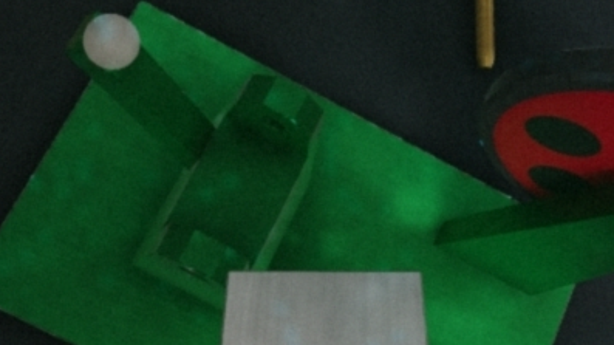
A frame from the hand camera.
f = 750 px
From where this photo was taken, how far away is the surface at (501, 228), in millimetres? It's 263 millimetres away.
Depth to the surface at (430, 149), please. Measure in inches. The camera is 13 inches from the surface at (430, 149).
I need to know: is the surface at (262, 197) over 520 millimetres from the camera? No.
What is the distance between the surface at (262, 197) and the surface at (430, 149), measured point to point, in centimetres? My estimate is 12 centimetres.
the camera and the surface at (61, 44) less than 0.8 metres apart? Yes.
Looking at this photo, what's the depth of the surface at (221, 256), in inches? 8 inches, roughly.
